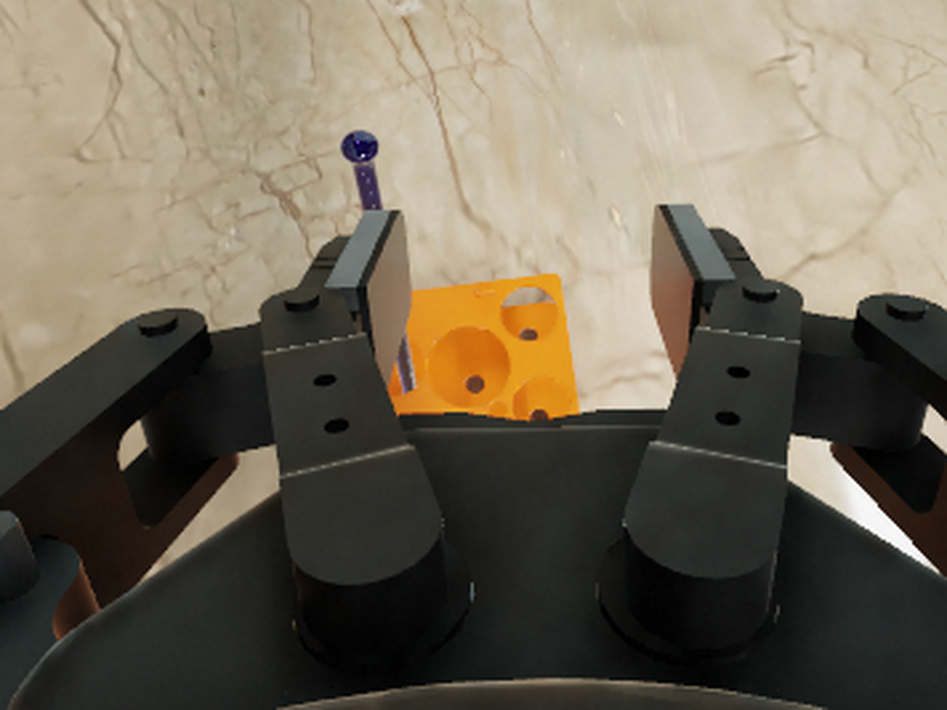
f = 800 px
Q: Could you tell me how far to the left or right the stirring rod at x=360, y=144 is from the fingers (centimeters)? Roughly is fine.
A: 4 centimeters left
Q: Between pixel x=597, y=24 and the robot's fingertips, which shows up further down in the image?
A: the robot's fingertips
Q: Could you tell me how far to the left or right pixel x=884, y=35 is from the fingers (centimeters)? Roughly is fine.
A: 17 centimeters right
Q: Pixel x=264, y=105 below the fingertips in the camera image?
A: no
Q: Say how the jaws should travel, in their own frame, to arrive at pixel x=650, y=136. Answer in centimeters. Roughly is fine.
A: 6 centimeters right, 4 centimeters down, 23 centimeters forward
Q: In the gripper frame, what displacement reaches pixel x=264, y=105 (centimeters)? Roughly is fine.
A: 12 centimeters left, 3 centimeters down, 24 centimeters forward
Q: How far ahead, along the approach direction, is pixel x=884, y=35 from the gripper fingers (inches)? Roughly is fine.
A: 10 inches
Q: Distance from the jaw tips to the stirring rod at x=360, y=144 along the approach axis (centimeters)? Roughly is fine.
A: 6 centimeters
